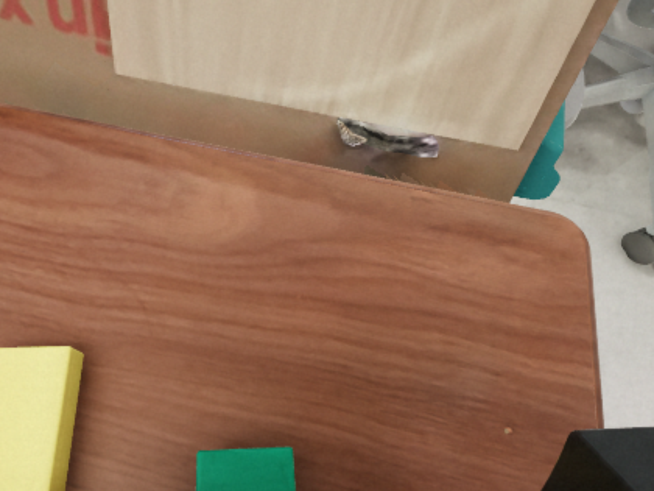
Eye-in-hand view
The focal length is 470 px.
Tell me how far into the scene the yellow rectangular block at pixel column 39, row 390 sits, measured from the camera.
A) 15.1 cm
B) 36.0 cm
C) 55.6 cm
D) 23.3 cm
A)
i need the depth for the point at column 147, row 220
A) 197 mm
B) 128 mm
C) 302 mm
A)
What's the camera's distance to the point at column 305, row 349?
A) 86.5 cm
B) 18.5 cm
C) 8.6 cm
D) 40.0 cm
B)
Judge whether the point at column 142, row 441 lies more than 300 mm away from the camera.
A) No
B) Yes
A)
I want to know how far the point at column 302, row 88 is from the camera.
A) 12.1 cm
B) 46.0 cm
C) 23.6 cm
C)
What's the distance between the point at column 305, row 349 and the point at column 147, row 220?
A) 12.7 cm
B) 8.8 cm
B)
